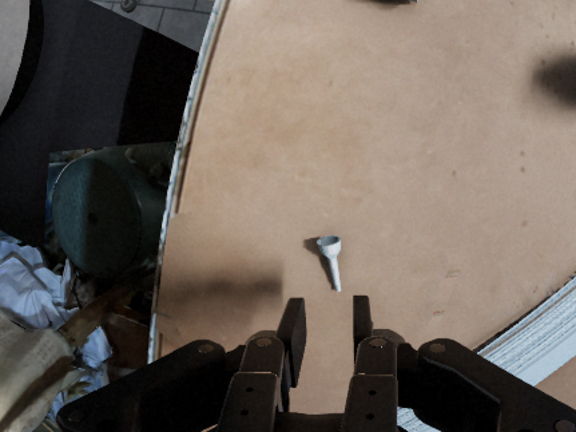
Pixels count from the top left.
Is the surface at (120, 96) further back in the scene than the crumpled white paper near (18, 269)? No.
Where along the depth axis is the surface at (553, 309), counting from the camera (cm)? 18.8 cm.
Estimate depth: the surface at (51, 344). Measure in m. 0.630 m.
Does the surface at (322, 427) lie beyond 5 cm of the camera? Yes.
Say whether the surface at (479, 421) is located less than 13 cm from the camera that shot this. Yes.
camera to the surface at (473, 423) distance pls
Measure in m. 0.085 m.
